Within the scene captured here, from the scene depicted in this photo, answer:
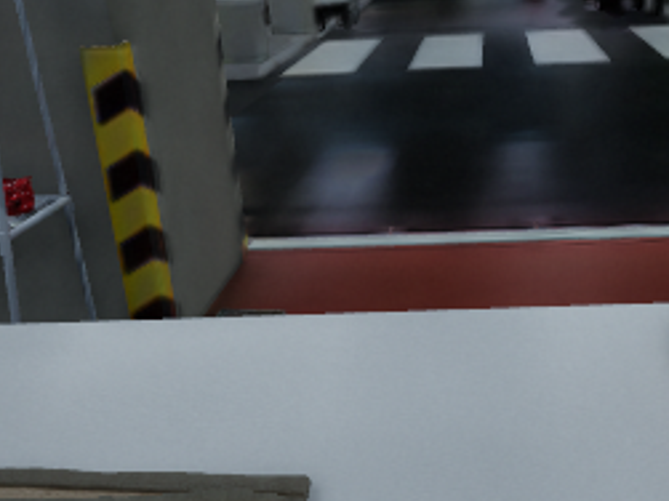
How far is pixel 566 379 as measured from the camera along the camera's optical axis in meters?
0.480

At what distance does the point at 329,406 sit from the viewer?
1.582 ft

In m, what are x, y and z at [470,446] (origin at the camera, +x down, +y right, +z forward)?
(0.094, 0.067, 0.432)

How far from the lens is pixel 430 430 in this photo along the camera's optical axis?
1.474 feet

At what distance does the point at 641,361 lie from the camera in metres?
0.490

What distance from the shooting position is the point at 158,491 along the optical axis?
0.420 m

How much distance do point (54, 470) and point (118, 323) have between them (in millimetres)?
174

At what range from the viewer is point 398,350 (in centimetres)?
53.4

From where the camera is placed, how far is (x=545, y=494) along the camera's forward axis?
0.391 metres

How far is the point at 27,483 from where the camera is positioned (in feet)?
1.435

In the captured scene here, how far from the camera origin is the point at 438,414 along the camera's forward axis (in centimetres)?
46.2

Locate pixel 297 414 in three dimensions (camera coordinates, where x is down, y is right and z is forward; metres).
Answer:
(0.085, -0.017, 0.478)

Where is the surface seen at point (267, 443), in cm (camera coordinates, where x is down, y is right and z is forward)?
(9.5, -3.1, 45.5)
